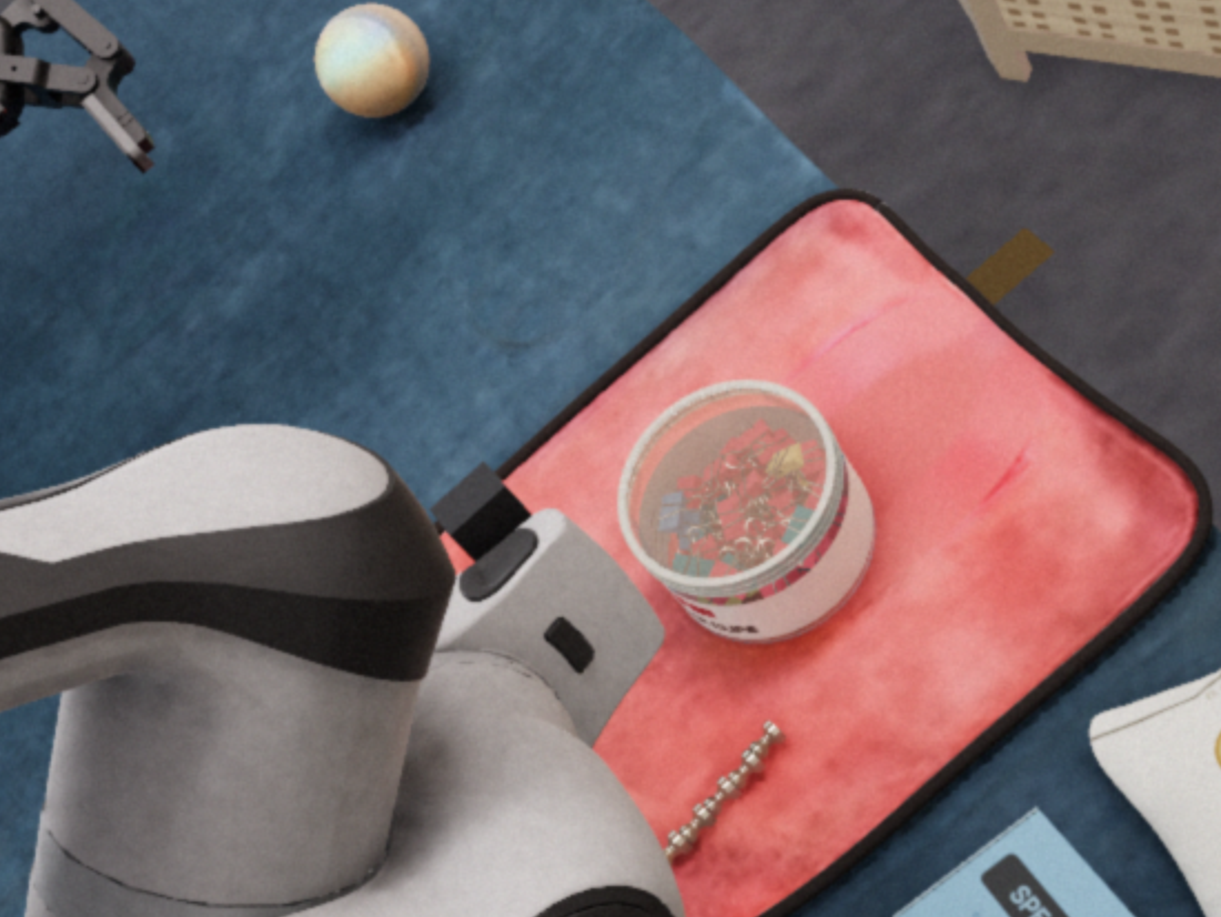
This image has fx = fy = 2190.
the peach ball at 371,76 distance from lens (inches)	49.1
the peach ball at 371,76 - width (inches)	2.5
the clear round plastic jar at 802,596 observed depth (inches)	39.0
